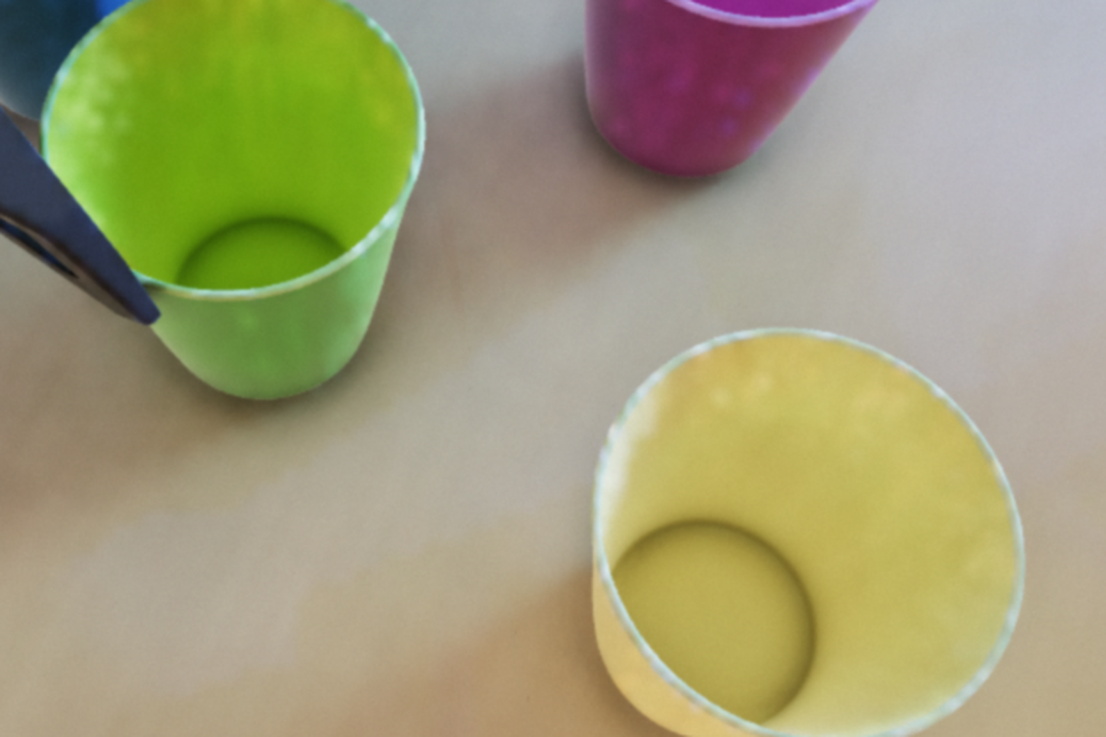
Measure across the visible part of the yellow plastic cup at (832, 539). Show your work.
Actual size ~ 8.3 cm
Edge pixels: (593, 539), (1022, 539)
Apparent size = 1022 - 593 = 429 px
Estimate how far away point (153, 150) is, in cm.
30.8
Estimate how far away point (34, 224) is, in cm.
21.7
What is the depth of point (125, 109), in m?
0.292
